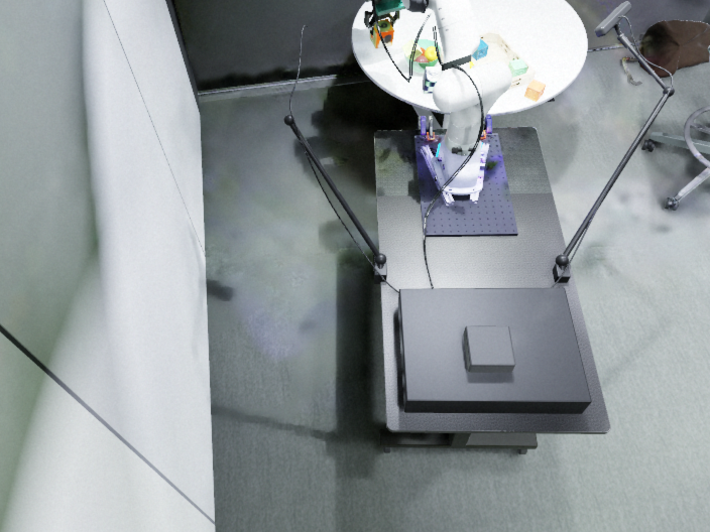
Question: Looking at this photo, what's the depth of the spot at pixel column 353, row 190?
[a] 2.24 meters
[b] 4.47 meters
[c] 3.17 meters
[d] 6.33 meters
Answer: c

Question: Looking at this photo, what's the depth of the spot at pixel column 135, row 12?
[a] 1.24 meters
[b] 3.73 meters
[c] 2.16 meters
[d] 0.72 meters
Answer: c

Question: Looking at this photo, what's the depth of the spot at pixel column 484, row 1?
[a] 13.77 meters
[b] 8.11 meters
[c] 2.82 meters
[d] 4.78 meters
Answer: c

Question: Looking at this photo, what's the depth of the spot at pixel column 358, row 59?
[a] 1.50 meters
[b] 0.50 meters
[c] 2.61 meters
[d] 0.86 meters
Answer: c

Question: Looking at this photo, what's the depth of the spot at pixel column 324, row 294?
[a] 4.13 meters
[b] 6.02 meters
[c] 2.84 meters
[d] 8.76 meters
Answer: c

